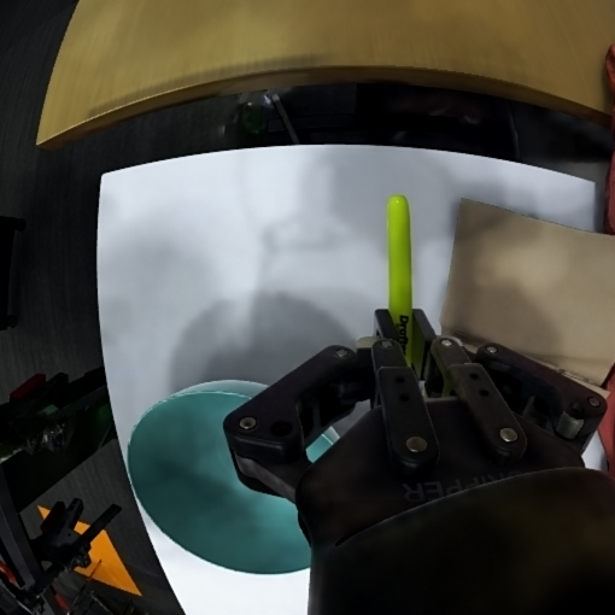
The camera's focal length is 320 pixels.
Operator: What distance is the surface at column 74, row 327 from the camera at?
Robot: About 1.062 m
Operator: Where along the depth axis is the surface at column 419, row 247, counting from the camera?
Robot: About 0.226 m
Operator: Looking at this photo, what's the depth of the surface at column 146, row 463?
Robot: About 0.214 m
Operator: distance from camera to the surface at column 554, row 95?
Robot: About 0.202 m
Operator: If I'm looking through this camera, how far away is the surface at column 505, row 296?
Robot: About 0.212 m
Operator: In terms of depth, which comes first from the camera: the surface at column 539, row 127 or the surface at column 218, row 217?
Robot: The surface at column 218, row 217
